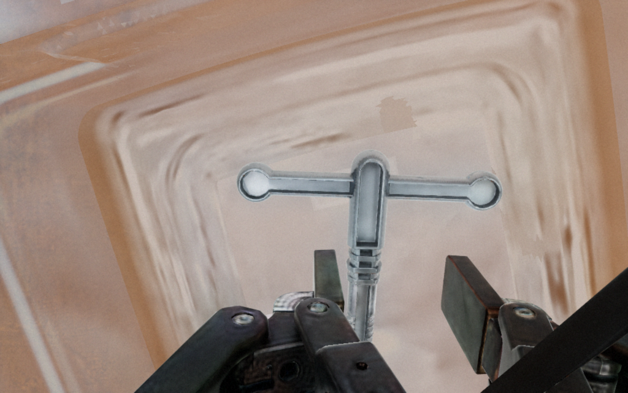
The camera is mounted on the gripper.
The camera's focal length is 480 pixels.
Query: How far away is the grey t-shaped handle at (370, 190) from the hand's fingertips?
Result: The gap between the jaw tips and the grey t-shaped handle at (370, 190) is about 54 millimetres.
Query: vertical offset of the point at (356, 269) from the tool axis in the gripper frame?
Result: In the gripper's own frame, the vertical correction needed to align with the point at (356, 269) is 18 millimetres down.
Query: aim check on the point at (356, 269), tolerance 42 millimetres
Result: yes
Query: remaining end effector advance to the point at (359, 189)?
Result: Moving straight along its axis, the tool tip reaches the level of the point at (359, 189) after 45 millimetres.
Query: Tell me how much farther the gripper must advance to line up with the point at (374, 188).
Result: Depth-wise, along the approach, the point at (374, 188) lies in front of the fingers by 50 millimetres.
